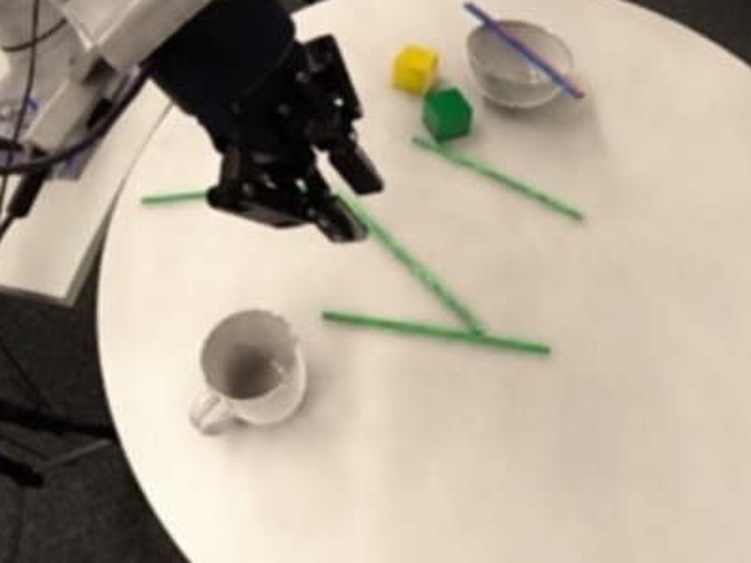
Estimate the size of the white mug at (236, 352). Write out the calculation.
True size ~ 10.2 cm
Opposite edges: (227, 315), (254, 422)
Size in pixels = sqrt((254 - 227)**2 + (422 - 315)**2) = 110 px
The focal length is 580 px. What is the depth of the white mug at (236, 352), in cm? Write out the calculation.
Distance = focal length * true size / size in pixels = 580 * 10.2 / 110 = 53.8 cm
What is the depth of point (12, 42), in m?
0.546
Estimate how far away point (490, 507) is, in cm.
54.9
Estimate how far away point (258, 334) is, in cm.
55.2
